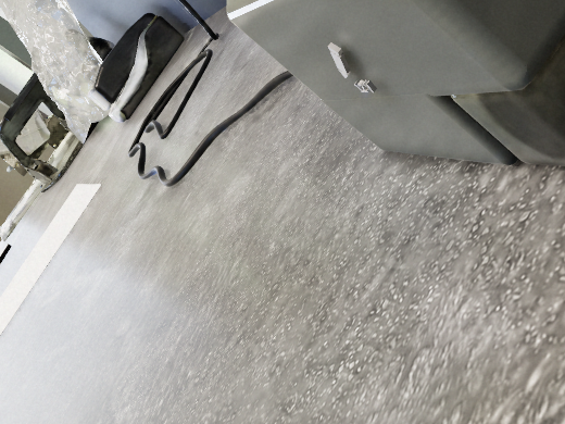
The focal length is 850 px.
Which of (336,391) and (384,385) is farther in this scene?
(336,391)

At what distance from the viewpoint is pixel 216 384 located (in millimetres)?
382

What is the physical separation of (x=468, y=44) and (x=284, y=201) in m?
0.24

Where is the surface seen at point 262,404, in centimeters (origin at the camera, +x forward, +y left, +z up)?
(33.2, 0.8, -7.5)

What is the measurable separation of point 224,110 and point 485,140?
45.6 centimetres

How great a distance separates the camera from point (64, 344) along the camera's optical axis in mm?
693

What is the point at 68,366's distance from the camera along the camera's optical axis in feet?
2.08

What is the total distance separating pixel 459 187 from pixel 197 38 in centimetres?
85.3

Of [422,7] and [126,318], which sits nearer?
[422,7]

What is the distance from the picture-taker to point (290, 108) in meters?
0.55

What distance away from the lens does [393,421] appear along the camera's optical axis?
0.25 metres

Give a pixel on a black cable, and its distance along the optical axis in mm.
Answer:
[154, 112], 937 mm

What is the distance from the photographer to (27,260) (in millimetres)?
1196

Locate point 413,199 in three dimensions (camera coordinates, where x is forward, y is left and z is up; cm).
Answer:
(32.8, -5.0, 0.5)

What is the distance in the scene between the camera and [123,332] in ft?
1.85

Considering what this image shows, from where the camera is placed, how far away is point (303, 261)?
0.38m

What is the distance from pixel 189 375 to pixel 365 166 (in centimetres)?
13.3

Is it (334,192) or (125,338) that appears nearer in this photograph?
(334,192)
